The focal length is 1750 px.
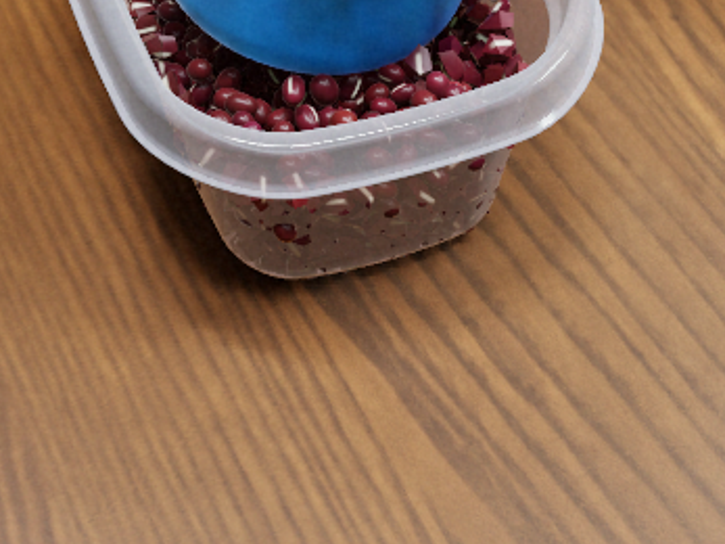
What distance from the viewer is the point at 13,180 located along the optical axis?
0.465 m

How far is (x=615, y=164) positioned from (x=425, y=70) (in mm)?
72

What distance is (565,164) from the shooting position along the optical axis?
0.471 metres

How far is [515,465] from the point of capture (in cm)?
41.8

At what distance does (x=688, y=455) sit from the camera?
42.1cm

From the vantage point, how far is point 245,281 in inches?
17.61

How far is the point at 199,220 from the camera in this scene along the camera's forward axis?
0.458m

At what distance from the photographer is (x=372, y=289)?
44.7 centimetres

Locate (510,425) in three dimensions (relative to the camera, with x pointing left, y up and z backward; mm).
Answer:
(-35, -36, -425)

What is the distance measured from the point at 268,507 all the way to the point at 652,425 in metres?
0.094

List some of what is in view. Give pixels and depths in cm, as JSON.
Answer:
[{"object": "clear plastic container", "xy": [548, 19], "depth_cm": 41.6}]

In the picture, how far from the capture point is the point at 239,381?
43.0 cm

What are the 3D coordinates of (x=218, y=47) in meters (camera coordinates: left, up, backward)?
(0.036, 0.056, -0.435)
